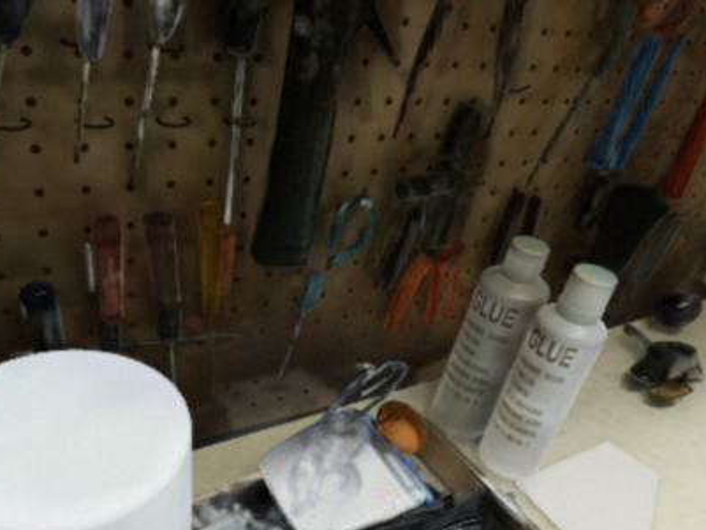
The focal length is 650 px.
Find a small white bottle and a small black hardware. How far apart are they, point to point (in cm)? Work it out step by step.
Small white bottle: at (558, 367), depth ≈ 45.1 cm
Small black hardware: at (669, 368), depth ≈ 63.1 cm
Offset in the image plane ≈ 17.7 cm
Depth offset = 63.1 − 45.1 = 18.0 cm
Distance = √(offset in the image plane² + depth offset²) = √(17.7² + 18.0²) = 25.2 cm
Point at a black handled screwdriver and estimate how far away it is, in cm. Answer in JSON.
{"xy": [243, 41], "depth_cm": 34.8}
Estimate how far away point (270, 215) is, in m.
0.387
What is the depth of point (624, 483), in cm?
52.6
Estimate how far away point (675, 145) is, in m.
0.634
